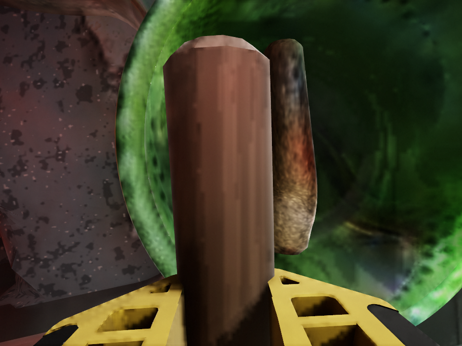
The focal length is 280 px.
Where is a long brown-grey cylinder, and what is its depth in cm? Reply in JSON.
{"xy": [238, 275], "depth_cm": 7.0}
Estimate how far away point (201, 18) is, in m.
0.170
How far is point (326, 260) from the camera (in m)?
0.249
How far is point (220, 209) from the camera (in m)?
0.069
